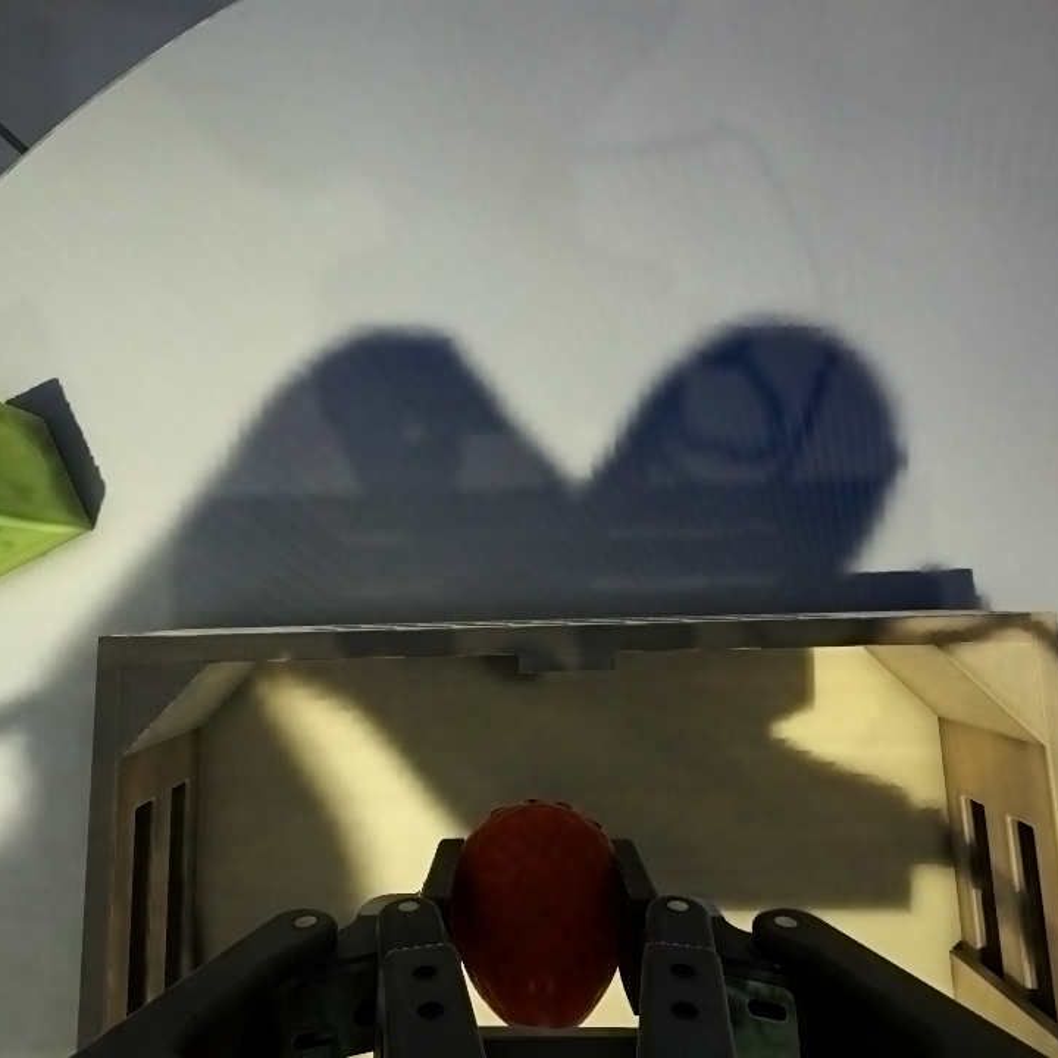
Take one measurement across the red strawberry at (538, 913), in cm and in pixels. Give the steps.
Real size ≈ 3.6 cm
Opposite edges: (458, 913), (616, 913)
Size in the image = 616 - 458 = 158 px
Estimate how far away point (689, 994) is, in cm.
8.4
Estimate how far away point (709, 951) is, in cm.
9.4
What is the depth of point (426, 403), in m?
0.251
